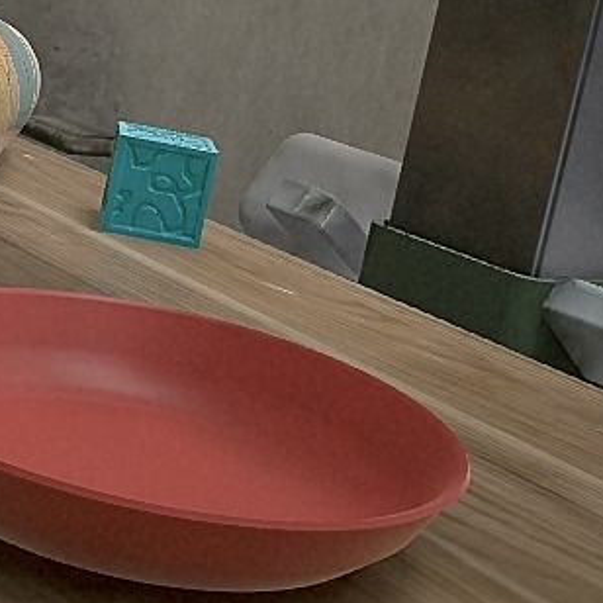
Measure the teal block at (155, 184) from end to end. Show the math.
Actual span ≈ 5.2 cm
Edges: (107, 175), (209, 195)
Apparent span = √((209 − 107)² + (195 − 175)²) = 104 px
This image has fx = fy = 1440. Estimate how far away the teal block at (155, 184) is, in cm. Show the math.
Depth = focal length × actual span ÷ apparent span = 1440 × 5.2 ÷ 104 = 72.0 cm
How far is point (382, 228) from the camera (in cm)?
97.6
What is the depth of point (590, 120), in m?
0.89
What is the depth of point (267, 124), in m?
1.86
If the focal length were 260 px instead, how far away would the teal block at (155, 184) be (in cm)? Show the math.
Depth = focal length × actual span ÷ apparent span = 260 × 5.2 ÷ 104 = 13.0 cm
